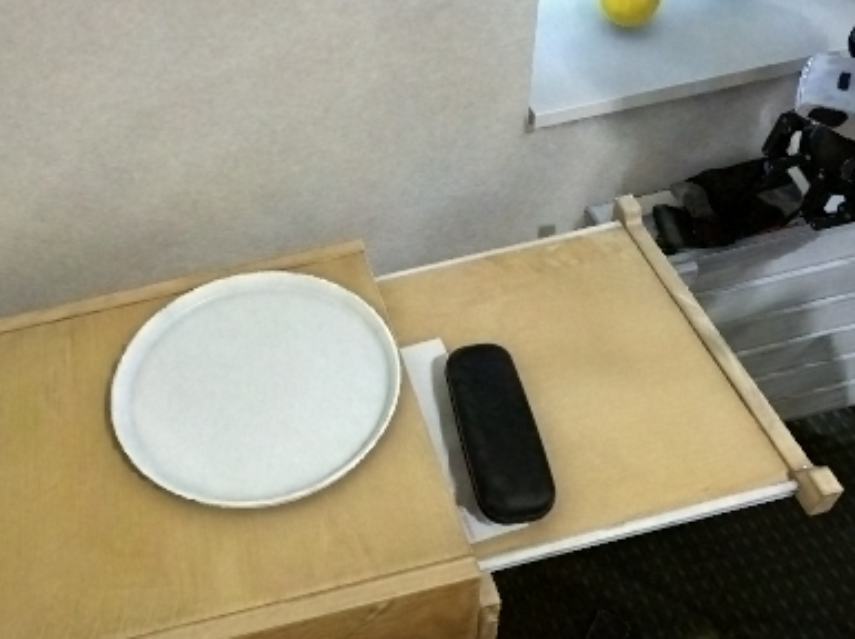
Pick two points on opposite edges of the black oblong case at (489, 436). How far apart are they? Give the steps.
Physical size: about 6.5 cm
Opposite edges: (462, 444), (534, 423)
Apparent size = sqrt((534 - 462)^2 + (444 - 423)^2) = 75 px
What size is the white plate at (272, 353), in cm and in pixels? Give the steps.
Physical size: about 26.5 cm
Opposite edges: (111, 389), (399, 389)
Apparent size = 399 - 111 = 288 px
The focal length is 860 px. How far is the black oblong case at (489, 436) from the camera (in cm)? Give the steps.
Distance = focal length * physical size / apparent size = 860 * 6.5 / 75 = 74.5 cm
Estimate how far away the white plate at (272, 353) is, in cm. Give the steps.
Distance = focal length * physical size / apparent size = 860 * 26.5 / 288 = 79.1 cm
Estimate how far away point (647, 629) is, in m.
1.339
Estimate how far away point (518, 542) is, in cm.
71.0
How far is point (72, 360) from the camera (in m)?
0.839
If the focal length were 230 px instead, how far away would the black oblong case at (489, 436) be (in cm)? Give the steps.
Distance = focal length * physical size / apparent size = 230 * 6.5 / 75 = 19.9 cm
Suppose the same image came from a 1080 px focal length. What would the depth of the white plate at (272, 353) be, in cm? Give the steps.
Distance = focal length * physical size / apparent size = 1080 * 26.5 / 288 = 99.4 cm
